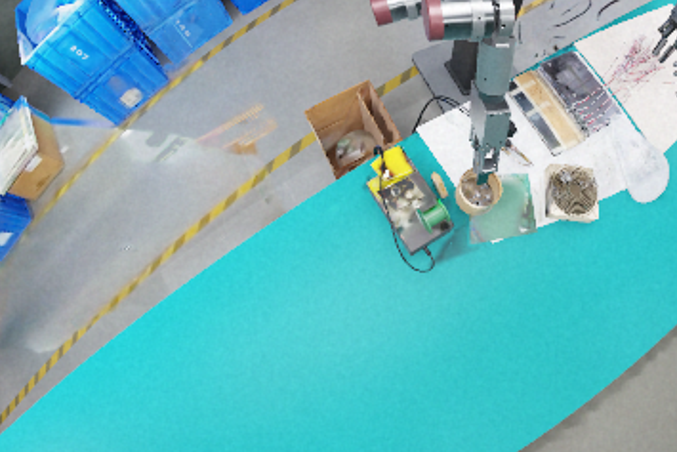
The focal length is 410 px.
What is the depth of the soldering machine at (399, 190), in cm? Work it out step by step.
True size ~ 20.1 cm
Edge pixels: (378, 156), (433, 242)
Size in pixels = sqrt((433 - 378)**2 + (242 - 156)**2) = 102 px
Distance = focal length * true size / size in pixels = 410 * 20.1 / 102 = 80.8 cm
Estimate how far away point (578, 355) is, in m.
0.793
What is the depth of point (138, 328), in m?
0.865
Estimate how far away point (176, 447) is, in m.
0.831
